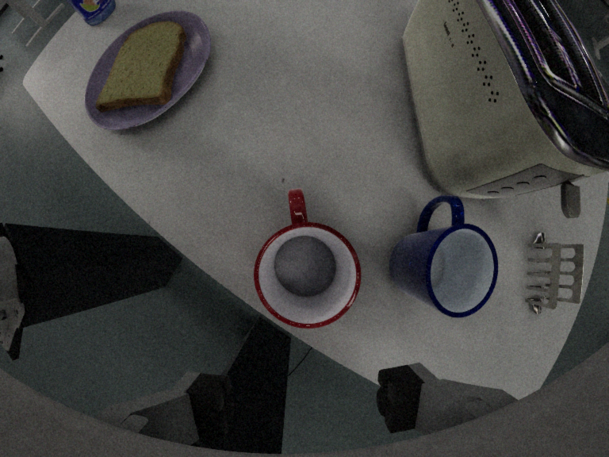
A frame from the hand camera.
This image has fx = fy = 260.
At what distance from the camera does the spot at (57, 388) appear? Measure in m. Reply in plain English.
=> Around 0.852 metres.
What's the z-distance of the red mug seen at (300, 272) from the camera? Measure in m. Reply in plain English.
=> I'd say 0.263 metres.
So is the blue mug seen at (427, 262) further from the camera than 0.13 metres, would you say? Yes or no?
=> Yes.
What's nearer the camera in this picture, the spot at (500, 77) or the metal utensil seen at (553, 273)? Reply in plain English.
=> The spot at (500, 77) is the nearer one.
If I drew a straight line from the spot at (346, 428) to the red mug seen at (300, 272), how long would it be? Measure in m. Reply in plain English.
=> It's about 1.032 metres.
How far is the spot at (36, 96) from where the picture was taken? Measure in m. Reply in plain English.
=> The depth is 0.280 metres.
